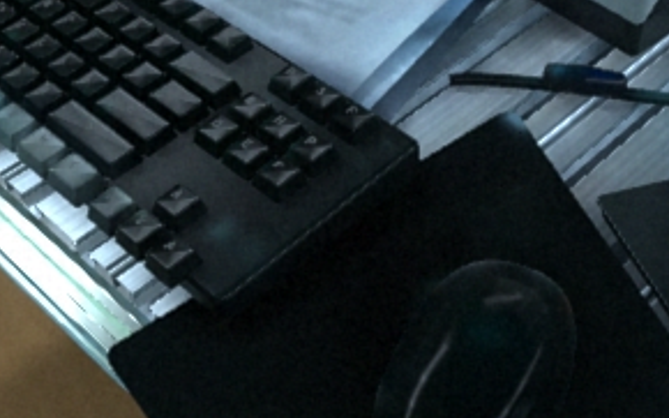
In camera coordinates, the spot at pixel (453, 63) has a depth of 50.7 cm.
The straight-line distance between the spot at pixel (584, 40) and the spot at pixel (633, 79) is 3.5 cm.
The direct distance between the spot at pixel (570, 116) and the spot at pixel (453, 63) works out to 6.3 cm.
From the camera's viewpoint, the farther of the spot at pixel (155, 183) and the spot at pixel (584, 40) is the spot at pixel (584, 40).
In the real scene, the spot at pixel (640, 361) and the spot at pixel (467, 197) are separated by 9.9 cm, point to point.
The distance from the camera to the spot at pixel (570, 116) is 48.0 cm.
The camera's distance to the spot at pixel (467, 197) comes out to 44.3 cm.
